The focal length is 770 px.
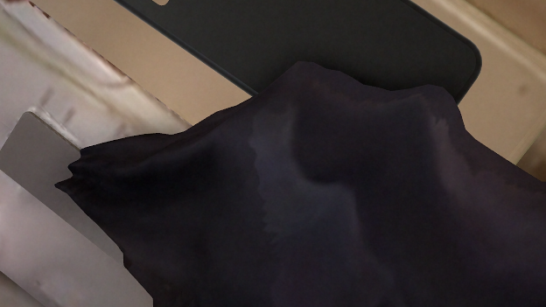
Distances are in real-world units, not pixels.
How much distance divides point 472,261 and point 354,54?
7.2 centimetres

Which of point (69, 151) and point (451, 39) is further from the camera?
point (69, 151)

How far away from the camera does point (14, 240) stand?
240 mm

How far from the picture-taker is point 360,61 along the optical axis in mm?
214

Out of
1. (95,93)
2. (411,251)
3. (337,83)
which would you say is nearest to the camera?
(411,251)

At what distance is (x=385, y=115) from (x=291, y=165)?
2.7 centimetres

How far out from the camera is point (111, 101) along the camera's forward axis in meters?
0.227

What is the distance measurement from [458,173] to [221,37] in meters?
0.080

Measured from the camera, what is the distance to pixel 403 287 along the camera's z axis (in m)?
0.169

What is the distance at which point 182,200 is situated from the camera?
7.83 inches

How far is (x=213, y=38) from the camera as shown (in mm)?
220

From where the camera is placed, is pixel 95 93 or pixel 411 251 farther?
pixel 95 93

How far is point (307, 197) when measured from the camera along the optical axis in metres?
0.186

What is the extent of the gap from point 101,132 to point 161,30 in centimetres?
3.6

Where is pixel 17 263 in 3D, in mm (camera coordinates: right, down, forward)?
(-79, 34, 240)

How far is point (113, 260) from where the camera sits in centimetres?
23.6

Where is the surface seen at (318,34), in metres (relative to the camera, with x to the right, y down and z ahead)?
(0.013, -0.033, 0.216)

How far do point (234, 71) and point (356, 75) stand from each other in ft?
0.112

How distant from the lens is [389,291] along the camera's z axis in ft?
0.564

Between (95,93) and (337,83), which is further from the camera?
(95,93)

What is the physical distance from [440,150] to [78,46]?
109mm

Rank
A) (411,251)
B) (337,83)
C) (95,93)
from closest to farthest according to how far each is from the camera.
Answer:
(411,251) → (337,83) → (95,93)

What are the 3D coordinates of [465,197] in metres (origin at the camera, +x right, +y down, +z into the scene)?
(0.043, 0.010, 0.173)
